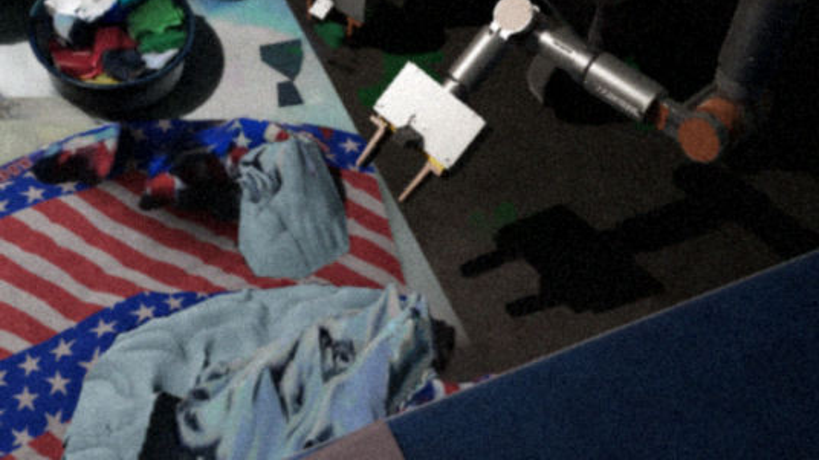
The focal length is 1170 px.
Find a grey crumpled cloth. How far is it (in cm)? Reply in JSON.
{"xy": [292, 226], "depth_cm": 176.4}
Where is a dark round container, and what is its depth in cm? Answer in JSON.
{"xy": [104, 92], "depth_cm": 181.7}
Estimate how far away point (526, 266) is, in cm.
182.6
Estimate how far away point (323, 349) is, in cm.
160.4
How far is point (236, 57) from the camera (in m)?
1.984
